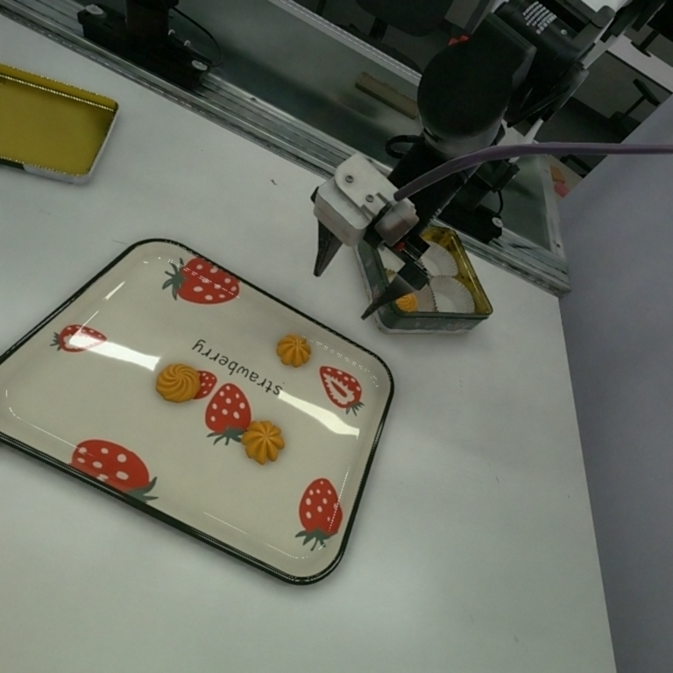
> Range to the orange flower cookie at (265, 446) in millimeters?
roughly 387 millimeters
> Range to the white strawberry tray at (82, 394) in millimeters?
roughly 366 millimeters
> Range to the rectangular cookie tin at (449, 239) in millimeters?
roughly 656 millimeters
